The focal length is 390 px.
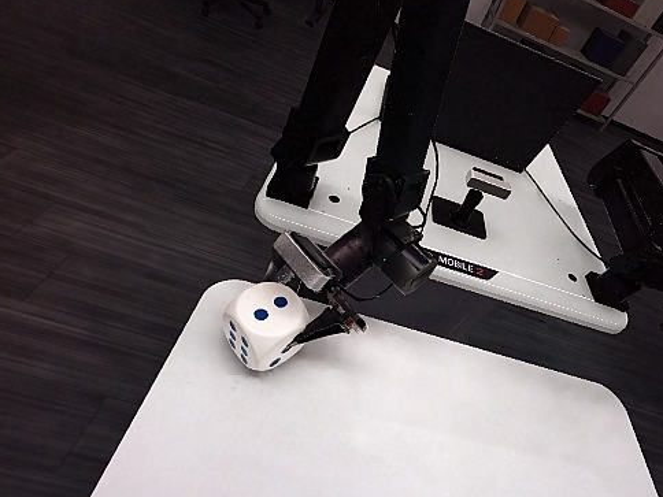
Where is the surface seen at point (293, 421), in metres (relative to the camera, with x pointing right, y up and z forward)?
(-0.043, -0.212, 0.480)

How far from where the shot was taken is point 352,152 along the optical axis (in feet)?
2.596

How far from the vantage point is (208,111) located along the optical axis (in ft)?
7.101

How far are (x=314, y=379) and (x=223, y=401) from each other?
114 millimetres

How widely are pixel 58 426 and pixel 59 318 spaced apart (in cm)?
31.8

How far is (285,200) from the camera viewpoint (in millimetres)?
632

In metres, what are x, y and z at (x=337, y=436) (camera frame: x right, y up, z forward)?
(0.010, -0.234, 0.477)

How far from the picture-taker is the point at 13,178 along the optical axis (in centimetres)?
153.3

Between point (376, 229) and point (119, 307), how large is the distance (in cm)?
106.8

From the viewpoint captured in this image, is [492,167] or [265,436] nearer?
[265,436]

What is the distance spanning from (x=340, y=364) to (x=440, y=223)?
31.4 cm

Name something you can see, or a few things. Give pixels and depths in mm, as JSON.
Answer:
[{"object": "white die", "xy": [256, 338], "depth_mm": 456}]

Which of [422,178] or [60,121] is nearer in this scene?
[422,178]

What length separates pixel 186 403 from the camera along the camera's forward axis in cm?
47.1

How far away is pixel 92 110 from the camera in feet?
6.299

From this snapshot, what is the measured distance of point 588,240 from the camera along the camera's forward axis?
797 mm

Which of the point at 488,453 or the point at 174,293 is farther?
the point at 174,293

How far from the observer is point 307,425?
18.88 inches
